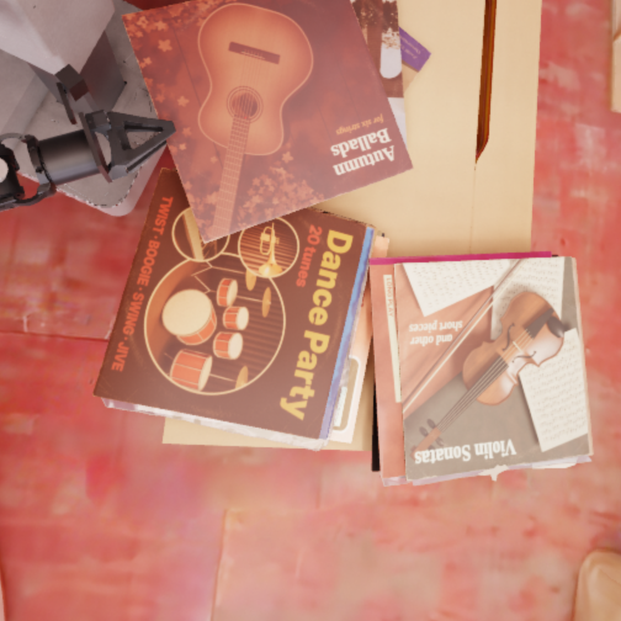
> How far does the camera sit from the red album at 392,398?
30 inches
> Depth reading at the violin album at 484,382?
31 inches
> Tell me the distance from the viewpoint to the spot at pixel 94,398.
57 inches
